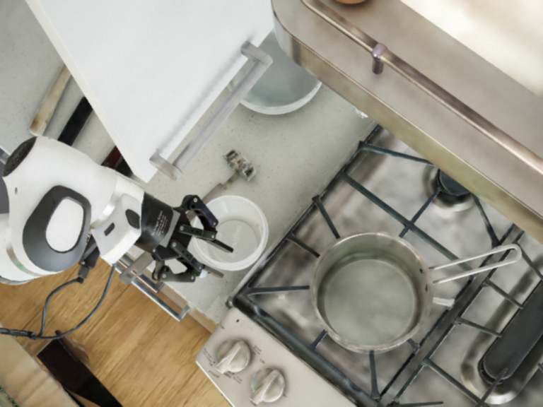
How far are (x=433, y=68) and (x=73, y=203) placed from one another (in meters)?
0.64

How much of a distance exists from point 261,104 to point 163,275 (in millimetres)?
376

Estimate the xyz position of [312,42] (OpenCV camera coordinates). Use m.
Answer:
(0.033, -0.128, 0.772)

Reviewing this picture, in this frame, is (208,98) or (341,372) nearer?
(208,98)

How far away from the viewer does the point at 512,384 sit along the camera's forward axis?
1499 mm

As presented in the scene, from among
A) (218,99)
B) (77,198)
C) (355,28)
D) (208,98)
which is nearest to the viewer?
(355,28)

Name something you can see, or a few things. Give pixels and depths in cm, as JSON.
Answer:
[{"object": "open cupboard door", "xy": [139, 98], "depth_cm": 91.6}, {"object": "steel saucepan", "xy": [346, 290], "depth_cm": 148.4}, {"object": "range knob", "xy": [272, 382], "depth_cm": 146.2}]

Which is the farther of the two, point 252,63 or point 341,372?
point 252,63

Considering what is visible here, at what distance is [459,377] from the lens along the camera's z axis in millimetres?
1516

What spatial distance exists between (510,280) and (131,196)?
2.063 feet

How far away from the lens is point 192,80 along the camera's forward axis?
100.2cm

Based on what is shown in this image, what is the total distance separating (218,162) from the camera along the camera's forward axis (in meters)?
1.60

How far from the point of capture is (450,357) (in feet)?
5.00

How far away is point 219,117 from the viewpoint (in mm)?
1042

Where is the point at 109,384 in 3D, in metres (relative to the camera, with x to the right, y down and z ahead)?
(-0.401, 0.448, 2.410)

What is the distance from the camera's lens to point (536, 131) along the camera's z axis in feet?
2.43

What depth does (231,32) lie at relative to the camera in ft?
3.32

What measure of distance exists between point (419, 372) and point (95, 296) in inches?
46.02
